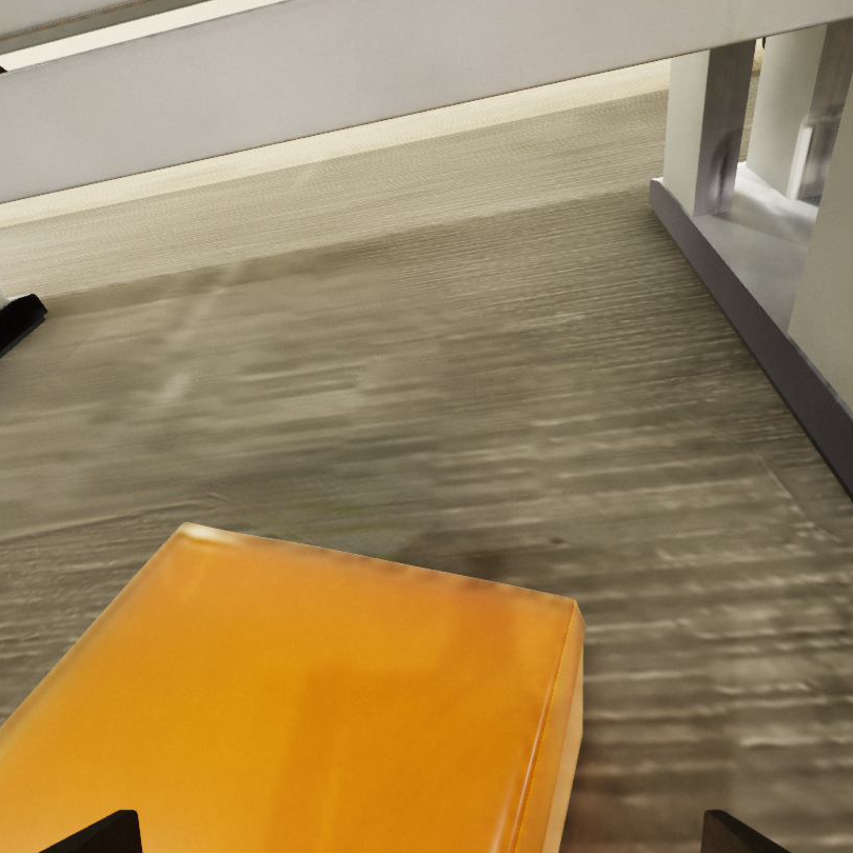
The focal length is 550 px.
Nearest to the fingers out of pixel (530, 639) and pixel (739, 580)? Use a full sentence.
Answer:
Comparing pixel (530, 639) with pixel (739, 580), the fingertips are nearer to pixel (530, 639).
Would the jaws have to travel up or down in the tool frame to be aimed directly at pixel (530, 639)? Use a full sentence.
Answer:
For pointing at pixel (530, 639), the required vertical shift in the gripper frame is down.
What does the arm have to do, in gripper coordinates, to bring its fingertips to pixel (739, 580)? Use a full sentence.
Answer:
The hand-frame displacement from the fingertips to pixel (739, 580) is 23.0 cm to the right, 7.5 cm down and 32.5 cm forward.
